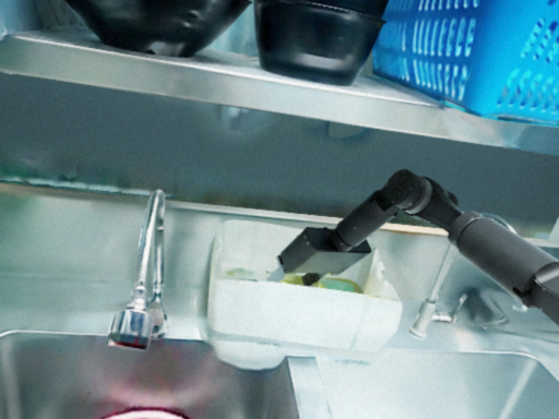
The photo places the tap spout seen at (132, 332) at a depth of 45 cm.
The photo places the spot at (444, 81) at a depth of 50 cm.
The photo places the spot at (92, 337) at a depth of 69 cm.
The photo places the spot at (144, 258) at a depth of 50 cm.
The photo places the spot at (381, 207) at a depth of 63 cm.
